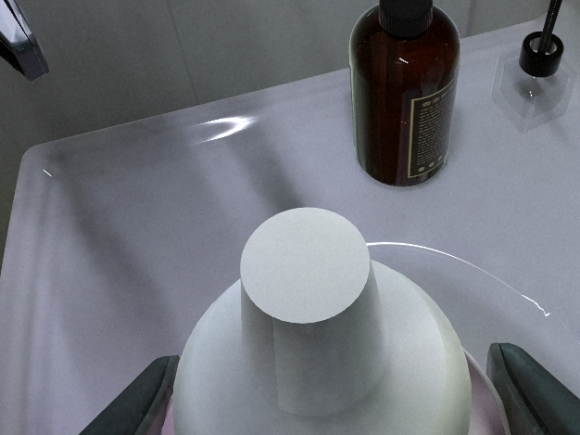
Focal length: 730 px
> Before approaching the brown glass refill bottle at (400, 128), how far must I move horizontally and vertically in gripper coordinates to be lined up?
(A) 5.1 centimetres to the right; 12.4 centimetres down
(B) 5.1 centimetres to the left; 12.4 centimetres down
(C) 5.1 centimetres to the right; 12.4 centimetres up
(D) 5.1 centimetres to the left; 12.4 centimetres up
(A)
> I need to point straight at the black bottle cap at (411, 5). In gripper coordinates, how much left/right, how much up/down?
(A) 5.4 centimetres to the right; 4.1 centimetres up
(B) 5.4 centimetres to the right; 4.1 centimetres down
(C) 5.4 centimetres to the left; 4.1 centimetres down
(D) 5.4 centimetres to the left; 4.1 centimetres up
(B)
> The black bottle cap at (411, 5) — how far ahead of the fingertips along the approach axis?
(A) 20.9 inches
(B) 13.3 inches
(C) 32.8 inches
(B)
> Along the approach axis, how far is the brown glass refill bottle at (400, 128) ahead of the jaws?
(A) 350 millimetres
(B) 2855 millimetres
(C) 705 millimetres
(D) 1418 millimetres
(A)
